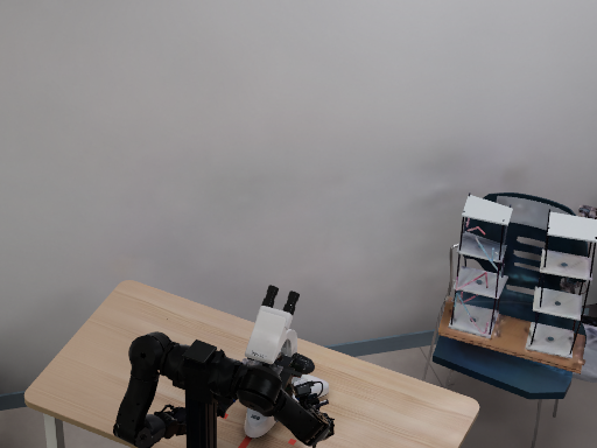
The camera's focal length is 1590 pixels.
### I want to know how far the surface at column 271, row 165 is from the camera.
Around 5.22 m.

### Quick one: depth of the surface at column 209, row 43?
Around 4.87 m.

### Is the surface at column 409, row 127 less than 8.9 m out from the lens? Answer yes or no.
Yes.

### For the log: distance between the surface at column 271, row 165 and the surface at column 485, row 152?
Around 0.75 m.

